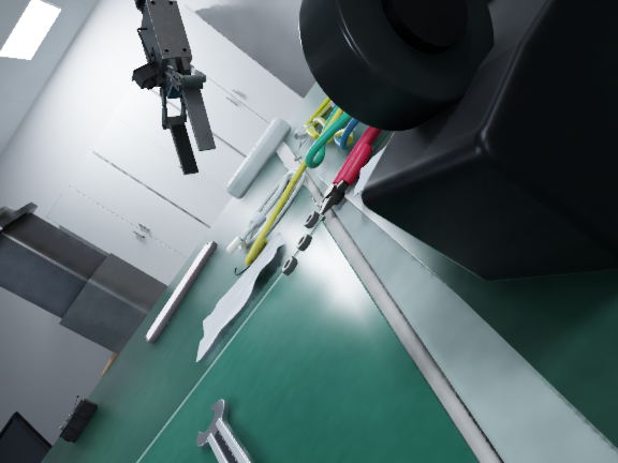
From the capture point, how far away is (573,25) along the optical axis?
0.10m

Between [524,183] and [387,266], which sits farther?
[387,266]

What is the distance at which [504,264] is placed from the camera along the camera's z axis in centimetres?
12.4

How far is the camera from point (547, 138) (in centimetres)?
9.4

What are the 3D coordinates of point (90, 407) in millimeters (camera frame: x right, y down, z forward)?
(-349, 283, 768)

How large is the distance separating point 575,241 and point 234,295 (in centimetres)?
33.6

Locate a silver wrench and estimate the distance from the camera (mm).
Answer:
(230, 444), 224 mm

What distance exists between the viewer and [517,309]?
0.417 ft

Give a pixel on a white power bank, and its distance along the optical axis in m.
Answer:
[241,182], 0.772 m

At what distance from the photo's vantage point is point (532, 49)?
0.10 m

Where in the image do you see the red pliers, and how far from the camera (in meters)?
(333, 192), 0.316 meters

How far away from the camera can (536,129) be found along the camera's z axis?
0.09m

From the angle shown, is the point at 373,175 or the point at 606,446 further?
the point at 373,175

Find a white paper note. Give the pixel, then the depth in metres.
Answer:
(224,303), 0.412 metres

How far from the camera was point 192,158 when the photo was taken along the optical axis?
2.263 ft

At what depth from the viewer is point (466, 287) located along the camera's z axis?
0.497 feet

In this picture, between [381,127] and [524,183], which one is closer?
[524,183]

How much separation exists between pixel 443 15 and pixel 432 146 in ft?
0.10

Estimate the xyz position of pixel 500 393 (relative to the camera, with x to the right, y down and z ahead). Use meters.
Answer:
(0.049, 0.041, 0.118)

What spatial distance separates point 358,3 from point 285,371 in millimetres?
181

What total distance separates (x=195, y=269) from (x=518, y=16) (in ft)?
2.03
